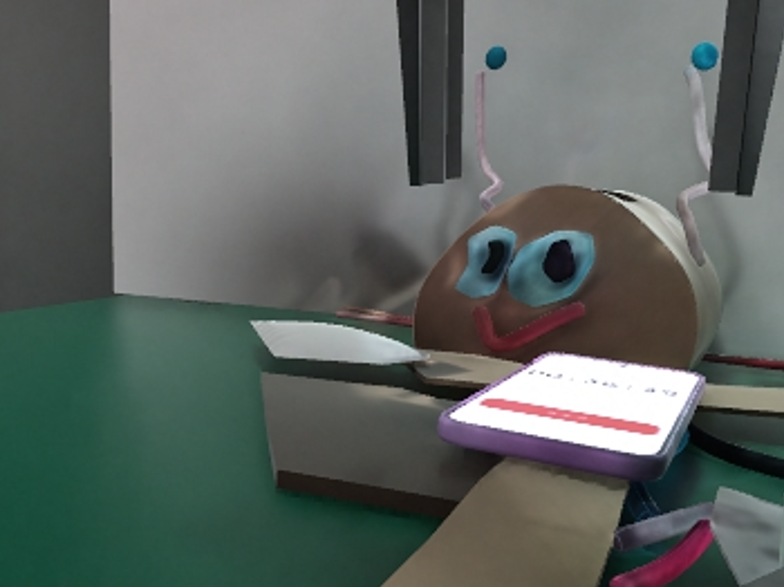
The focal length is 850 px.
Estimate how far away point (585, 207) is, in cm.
44.6
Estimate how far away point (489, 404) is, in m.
0.315
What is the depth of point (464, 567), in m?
0.203
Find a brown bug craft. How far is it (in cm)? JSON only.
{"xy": [527, 308], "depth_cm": 46.5}
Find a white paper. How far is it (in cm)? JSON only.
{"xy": [325, 341], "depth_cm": 44.7}
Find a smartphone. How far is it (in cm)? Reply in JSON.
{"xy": [561, 399], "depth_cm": 32.9}
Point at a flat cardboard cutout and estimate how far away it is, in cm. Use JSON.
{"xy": [527, 520], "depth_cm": 23.2}
